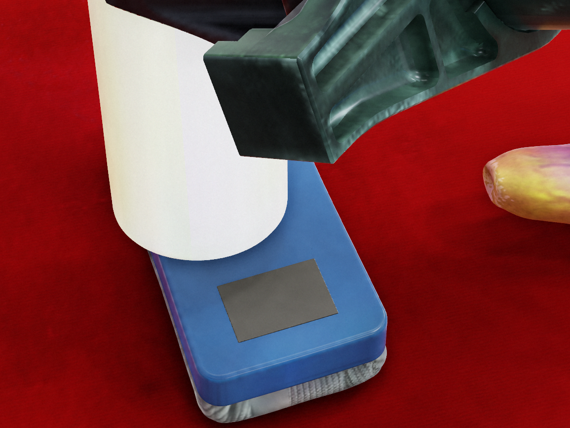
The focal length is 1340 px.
- pixel (x=147, y=289) vs pixel (x=519, y=15) closest: Pixel (x=519, y=15)
- pixel (x=89, y=344) depth estimate: 39.3 cm
- line length pixel (x=147, y=289) to pixel (x=89, y=344): 2.5 cm
- pixel (x=409, y=59)/pixel (x=520, y=138) farther from lens: Pixel (x=520, y=138)
- pixel (x=435, y=216) depth value: 42.2 cm
- pixel (x=58, y=240) camera distance: 41.6 cm
- 3D dist pixel (x=435, y=216) to pixel (x=58, y=240): 11.8 cm
